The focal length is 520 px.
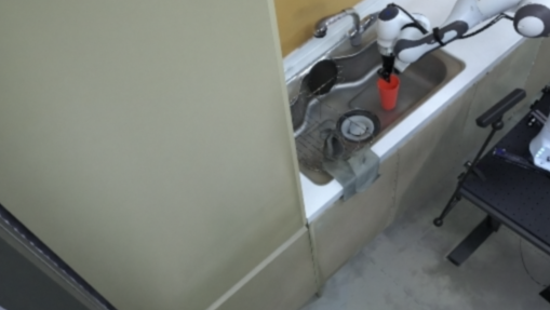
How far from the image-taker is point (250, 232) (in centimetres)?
165.0

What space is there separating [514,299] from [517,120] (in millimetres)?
1062

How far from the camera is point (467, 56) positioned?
7.308ft

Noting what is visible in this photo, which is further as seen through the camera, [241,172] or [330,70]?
[330,70]

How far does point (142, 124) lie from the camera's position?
1042mm

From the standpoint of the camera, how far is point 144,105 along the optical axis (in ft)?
3.33

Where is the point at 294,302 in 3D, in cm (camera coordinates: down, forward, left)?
(67.0, 235.1, -8.1)

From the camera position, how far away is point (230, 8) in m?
1.02

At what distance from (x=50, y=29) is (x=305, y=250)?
4.821ft

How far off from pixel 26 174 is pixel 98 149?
5.70 inches

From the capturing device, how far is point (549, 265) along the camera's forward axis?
2556mm

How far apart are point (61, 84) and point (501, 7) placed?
1.33 metres

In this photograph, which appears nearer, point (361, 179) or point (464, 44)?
point (361, 179)

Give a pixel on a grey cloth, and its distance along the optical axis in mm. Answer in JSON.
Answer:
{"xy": [358, 162], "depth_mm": 1979}

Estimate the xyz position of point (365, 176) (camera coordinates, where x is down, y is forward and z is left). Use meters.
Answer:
(0.082, 1.981, -0.334)

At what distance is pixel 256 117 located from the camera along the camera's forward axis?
1.30 metres

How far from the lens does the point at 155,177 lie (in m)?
1.17
